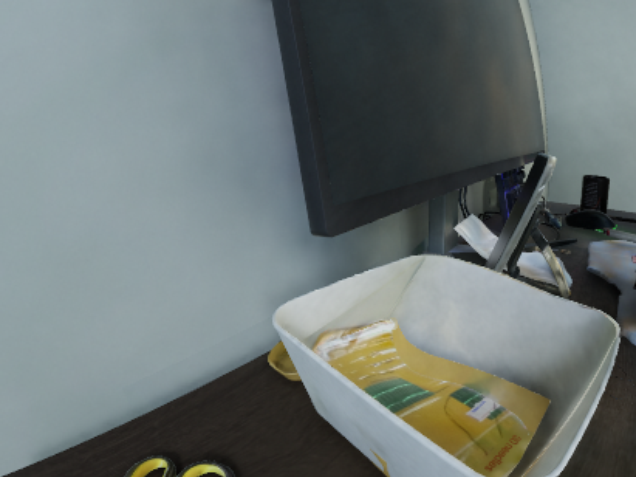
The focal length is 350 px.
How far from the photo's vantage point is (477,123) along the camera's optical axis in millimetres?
344

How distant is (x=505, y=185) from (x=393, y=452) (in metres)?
0.596

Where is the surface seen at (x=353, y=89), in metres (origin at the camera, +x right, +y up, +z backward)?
(0.022, 0.090, -0.198)

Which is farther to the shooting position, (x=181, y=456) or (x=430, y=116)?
(x=430, y=116)

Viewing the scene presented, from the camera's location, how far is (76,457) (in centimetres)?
19.3

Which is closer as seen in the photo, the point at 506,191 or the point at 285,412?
the point at 285,412

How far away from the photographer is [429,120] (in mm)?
265

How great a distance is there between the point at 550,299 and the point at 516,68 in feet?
1.584

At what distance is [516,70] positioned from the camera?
1.620ft

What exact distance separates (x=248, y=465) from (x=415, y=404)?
0.119 metres

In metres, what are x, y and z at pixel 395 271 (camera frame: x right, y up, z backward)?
(0.062, -0.026, -0.277)

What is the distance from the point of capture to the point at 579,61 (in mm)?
1419

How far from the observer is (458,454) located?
6.04 inches

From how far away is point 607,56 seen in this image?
1289 mm

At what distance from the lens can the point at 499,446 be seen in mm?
152

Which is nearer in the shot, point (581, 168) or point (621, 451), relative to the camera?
point (621, 451)

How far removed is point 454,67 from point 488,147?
0.367 feet
